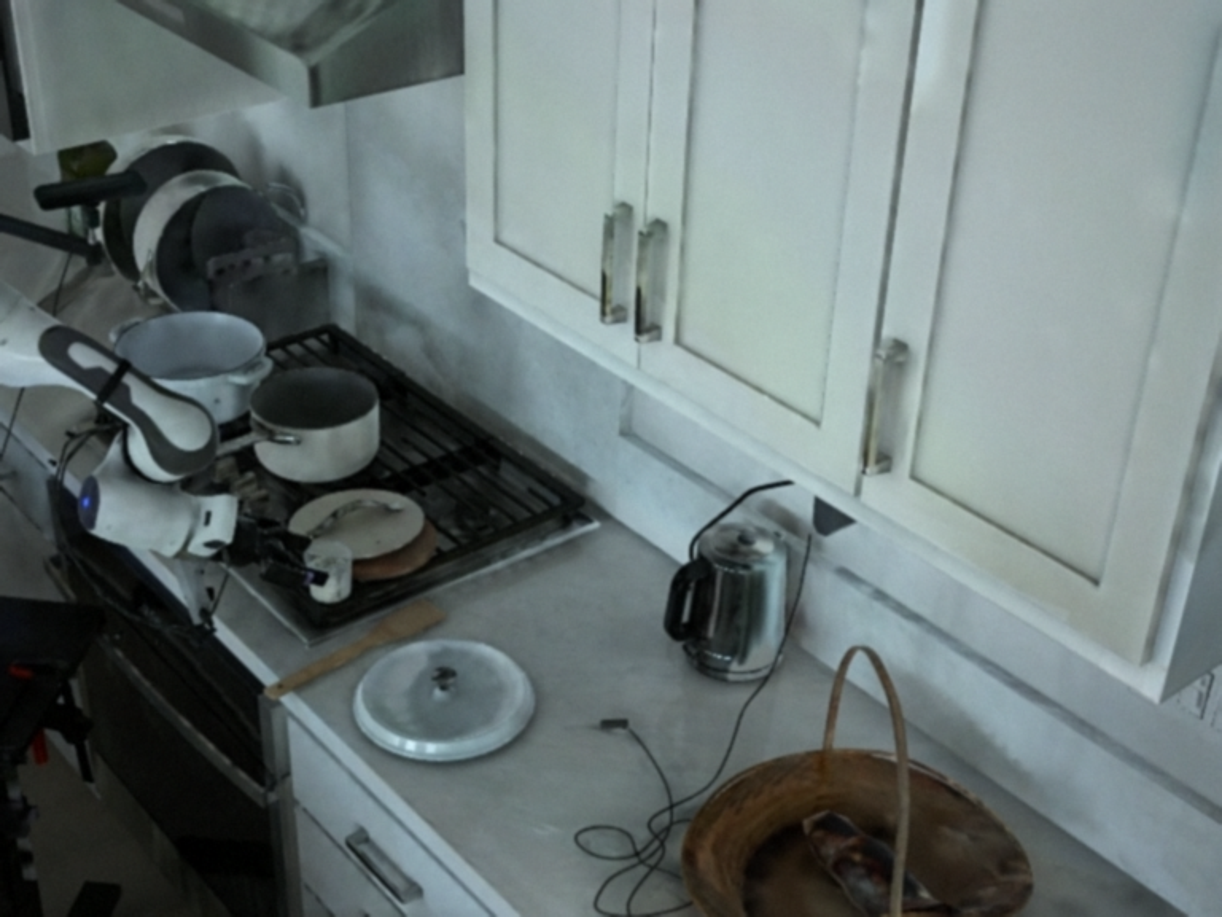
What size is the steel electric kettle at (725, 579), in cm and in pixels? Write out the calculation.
Actual size ≈ 20.4 cm
Edge pixels: (722, 671), (727, 524)
Apparent size = √((727 - 722)² + (671 - 524)²) = 147 px
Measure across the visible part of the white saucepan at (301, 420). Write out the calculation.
Actual size ≈ 20.5 cm
Edge pixels: (250, 407), (378, 440)
Apparent size = √((378 - 250)² + (440 - 407)²) = 132 px
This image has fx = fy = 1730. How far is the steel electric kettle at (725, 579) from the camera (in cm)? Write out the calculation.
Distance from the camera = focal length · actual size / apparent size = 1730 · 20.4 / 147 = 240.1 cm
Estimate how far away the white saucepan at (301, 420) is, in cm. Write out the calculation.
Distance from the camera = focal length · actual size / apparent size = 1730 · 20.5 / 132 = 268.7 cm
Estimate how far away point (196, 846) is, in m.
2.916
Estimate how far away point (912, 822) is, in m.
2.131
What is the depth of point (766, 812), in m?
2.110
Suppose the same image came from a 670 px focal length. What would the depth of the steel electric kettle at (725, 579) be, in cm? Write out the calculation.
Distance from the camera = focal length · actual size / apparent size = 670 · 20.4 / 147 = 93.0 cm
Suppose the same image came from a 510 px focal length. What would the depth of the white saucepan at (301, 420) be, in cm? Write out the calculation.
Distance from the camera = focal length · actual size / apparent size = 510 · 20.5 / 132 = 79.2 cm
